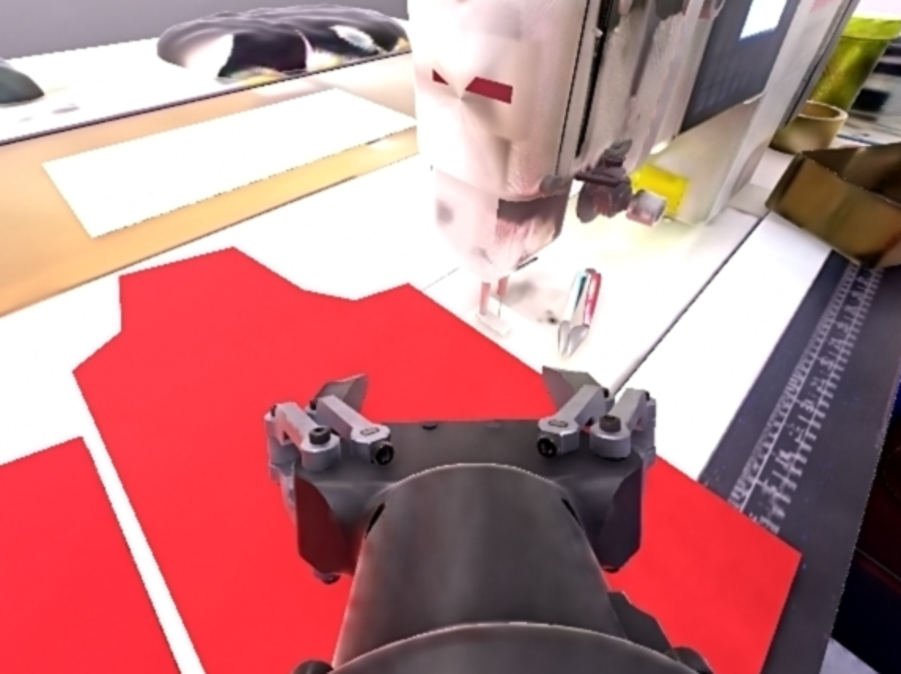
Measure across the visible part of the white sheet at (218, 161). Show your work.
Real size ≈ 43.0 cm
Endpoints: (67, 201), (404, 114)
Size in the image = √((404 − 67)² + (201 − 114)²) = 348 px
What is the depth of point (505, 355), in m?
0.31
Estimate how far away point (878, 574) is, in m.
0.58
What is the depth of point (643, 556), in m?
0.21
